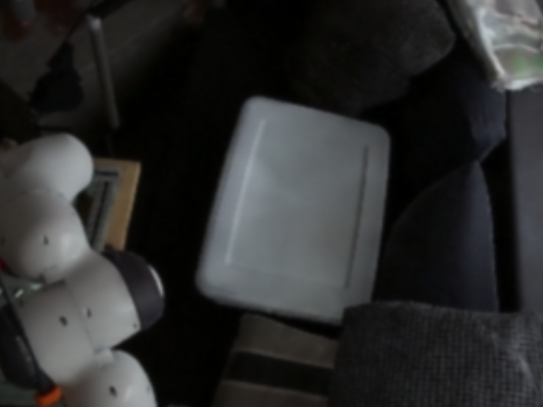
- camera depth of the white plastic lid near <305, 228> (m): 1.82
- the surface at <230, 254> or the surface at <400, 202> nearer camera: surface at <230, 254>
- lens-to-gray pillow near <340, 49> distance (m): 1.95
- depth of the surface at <368, 114> (m): 2.16
